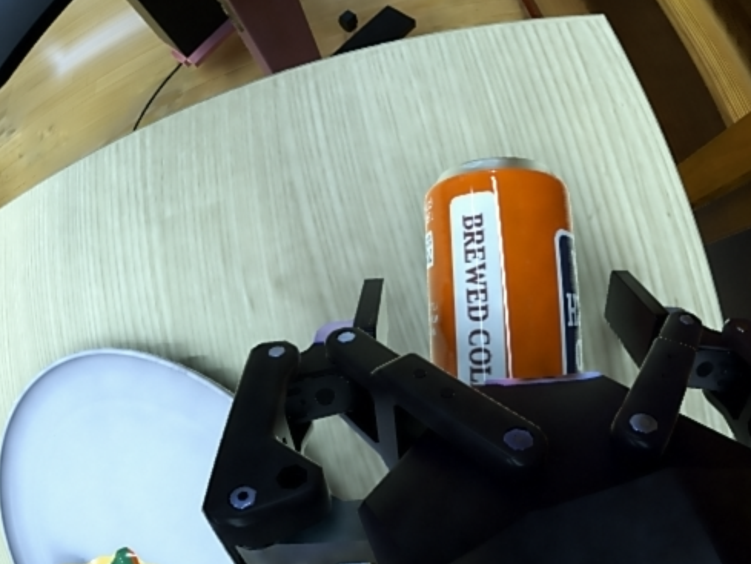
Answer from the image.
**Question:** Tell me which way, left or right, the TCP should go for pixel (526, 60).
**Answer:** Right

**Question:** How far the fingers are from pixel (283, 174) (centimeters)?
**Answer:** 11.5 cm

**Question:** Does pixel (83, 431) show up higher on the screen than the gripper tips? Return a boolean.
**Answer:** False

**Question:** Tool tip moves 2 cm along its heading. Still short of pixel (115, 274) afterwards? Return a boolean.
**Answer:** True

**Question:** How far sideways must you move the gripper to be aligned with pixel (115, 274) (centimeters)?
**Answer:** Left by 19.5 cm

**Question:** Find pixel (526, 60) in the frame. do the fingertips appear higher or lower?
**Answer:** Lower

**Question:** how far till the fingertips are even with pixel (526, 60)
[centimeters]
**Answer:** 8.5 cm

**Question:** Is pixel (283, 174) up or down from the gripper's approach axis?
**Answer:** Up

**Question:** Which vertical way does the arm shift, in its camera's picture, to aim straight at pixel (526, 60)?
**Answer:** Up

